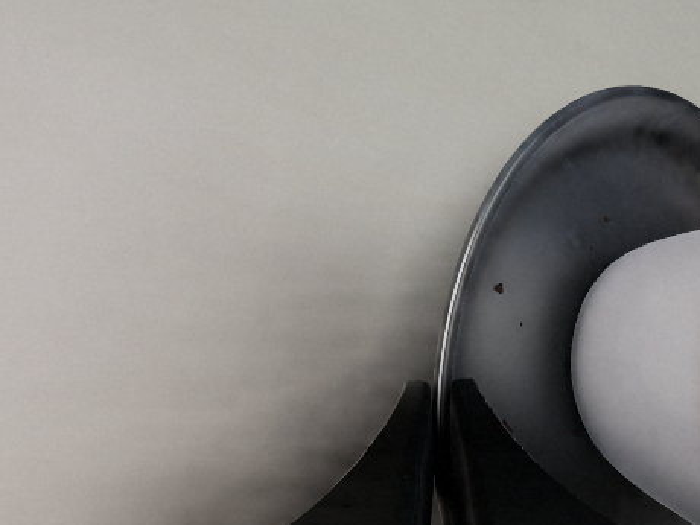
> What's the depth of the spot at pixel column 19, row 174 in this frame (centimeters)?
Approx. 14.1cm.
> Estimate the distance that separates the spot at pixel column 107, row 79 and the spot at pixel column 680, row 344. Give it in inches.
Approx. 6.7in.
